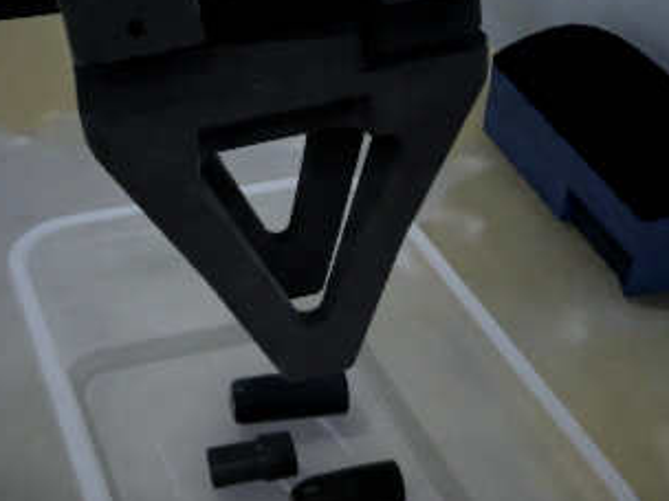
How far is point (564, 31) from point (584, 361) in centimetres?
15.0

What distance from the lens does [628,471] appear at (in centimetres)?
36.1

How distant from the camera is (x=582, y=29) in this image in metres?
0.487

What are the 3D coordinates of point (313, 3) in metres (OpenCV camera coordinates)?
(-0.004, -0.042, 0.212)

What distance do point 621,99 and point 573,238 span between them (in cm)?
5.2

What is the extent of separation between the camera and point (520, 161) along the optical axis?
19.21 inches

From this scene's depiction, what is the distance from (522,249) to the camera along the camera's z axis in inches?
17.76

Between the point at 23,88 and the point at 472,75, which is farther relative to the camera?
the point at 23,88

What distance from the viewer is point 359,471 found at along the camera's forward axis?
330 millimetres

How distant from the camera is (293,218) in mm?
273

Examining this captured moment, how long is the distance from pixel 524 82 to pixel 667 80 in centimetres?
5.4

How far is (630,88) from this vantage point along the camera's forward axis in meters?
0.452

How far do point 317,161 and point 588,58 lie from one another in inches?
9.30

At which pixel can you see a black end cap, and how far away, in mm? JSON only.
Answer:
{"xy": [225, 469], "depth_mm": 335}

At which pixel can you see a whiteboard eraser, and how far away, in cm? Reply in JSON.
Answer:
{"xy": [557, 82], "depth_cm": 47.0}

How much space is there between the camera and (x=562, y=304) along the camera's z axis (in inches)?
16.74

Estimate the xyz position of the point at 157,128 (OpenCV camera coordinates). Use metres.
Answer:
(-0.028, -0.019, 0.197)
